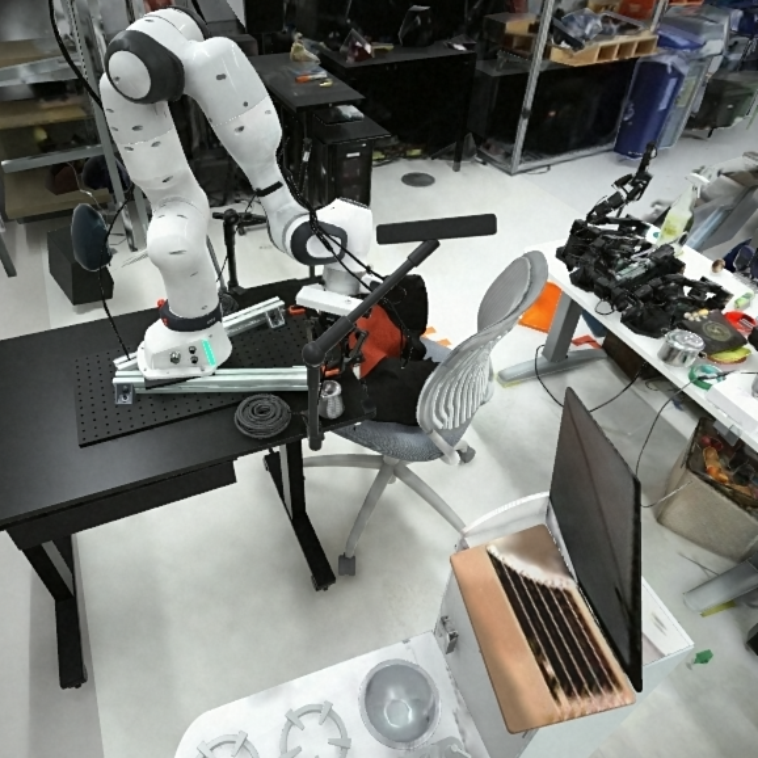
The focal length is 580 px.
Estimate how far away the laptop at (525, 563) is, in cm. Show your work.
Actual size ~ 28.7 cm
Edge pixels: (456, 581), (640, 535)
Size in the image = sqrt((640 - 456)**2 + (581 - 535)**2) = 190 px
Depth = focal length * actual size / size in the image = 580 * 28.7 / 190 = 87.6 cm
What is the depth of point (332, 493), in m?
2.116
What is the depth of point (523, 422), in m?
2.385
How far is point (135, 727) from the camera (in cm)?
155.1
